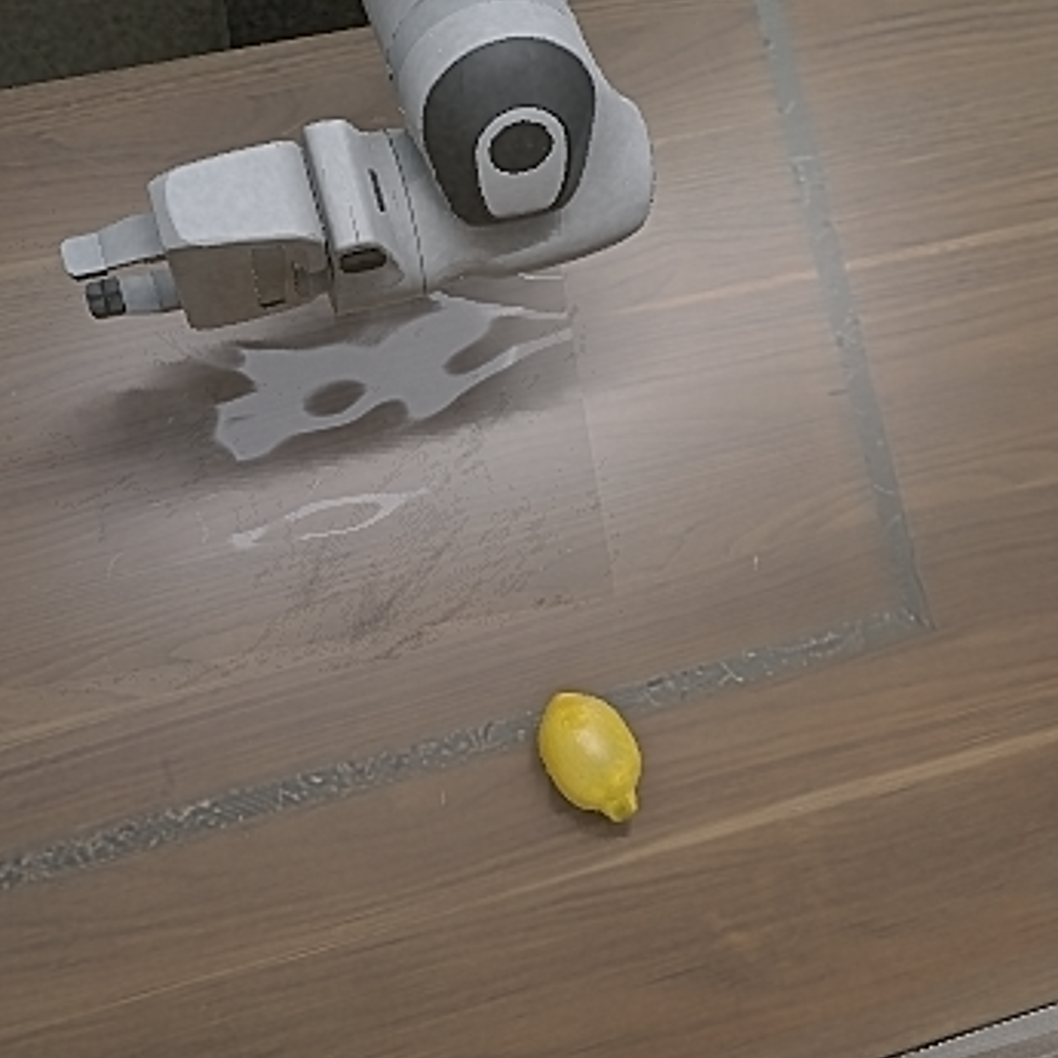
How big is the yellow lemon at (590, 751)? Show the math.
True size ≈ 6.9 cm
Opposite edges: (590, 696), (590, 808)
Size in pixels = 808 − 696 = 112 px
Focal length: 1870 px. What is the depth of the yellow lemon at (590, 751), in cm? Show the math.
Distance from the camera = focal length × true size / size in pixels = 1870 × 6.9 / 112 = 115.2 cm
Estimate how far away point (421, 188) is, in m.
0.939
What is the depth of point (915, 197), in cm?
128.1
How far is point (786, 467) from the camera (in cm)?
124.5
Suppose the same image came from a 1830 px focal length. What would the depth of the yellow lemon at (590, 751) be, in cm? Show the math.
Distance from the camera = focal length × true size / size in pixels = 1830 × 6.9 / 112 = 112.7 cm
